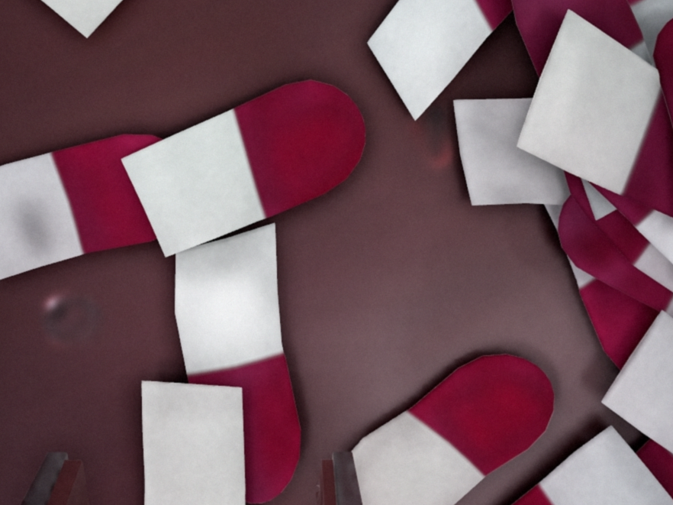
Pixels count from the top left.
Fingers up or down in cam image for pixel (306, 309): up
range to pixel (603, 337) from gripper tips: 3.7 in
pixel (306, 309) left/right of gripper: right
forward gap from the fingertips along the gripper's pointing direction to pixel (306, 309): 1.7 in
